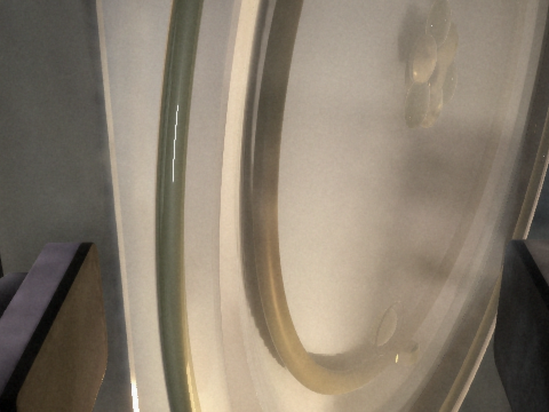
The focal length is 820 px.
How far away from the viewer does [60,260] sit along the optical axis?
11.0 cm

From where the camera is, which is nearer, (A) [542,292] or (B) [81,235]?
(A) [542,292]

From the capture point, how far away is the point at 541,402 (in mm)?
100

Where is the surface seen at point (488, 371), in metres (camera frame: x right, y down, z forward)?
(0.086, 0.066, 0.327)

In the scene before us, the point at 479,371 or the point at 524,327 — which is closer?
the point at 524,327

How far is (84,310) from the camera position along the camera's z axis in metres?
0.110

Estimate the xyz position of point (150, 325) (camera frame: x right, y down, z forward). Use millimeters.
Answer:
(-21, 21, 141)

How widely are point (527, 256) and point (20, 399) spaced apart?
0.066 metres

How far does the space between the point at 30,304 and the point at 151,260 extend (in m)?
0.040

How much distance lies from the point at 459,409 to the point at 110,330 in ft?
0.671

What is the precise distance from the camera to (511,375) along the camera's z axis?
0.114 m

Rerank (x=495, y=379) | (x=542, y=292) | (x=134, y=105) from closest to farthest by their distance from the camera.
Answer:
(x=542, y=292) → (x=134, y=105) → (x=495, y=379)

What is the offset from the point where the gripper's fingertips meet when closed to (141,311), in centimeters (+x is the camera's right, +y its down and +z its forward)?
(-2.6, 0.6, 1.2)

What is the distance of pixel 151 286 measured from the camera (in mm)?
140

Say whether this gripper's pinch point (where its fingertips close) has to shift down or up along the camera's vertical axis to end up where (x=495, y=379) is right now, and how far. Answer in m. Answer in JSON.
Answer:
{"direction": "down", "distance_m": 0.057}

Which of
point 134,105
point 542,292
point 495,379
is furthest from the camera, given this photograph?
point 495,379

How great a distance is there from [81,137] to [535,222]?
300 millimetres

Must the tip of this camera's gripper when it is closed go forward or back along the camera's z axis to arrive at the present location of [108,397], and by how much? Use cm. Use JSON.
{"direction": "forward", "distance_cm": 1.9}

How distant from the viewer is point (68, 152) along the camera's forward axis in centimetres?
12.4

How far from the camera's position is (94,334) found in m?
0.115

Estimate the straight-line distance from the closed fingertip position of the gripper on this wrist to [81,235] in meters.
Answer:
0.036

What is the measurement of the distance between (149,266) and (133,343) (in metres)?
0.013

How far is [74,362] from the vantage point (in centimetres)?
10.5

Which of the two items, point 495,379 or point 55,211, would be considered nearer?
point 55,211

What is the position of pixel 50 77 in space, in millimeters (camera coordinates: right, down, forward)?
(-33, -19, 120)

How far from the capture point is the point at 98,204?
12.5 cm
